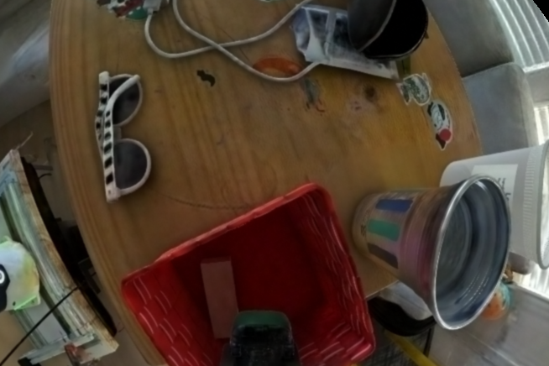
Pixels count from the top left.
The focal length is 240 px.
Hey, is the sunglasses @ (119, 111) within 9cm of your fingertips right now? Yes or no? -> no
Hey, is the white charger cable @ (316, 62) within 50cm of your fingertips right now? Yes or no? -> yes
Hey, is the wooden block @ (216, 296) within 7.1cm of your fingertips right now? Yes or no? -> no
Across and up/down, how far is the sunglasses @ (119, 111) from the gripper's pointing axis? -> left: 12.7cm and up: 15.7cm
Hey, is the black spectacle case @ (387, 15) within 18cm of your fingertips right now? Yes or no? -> no
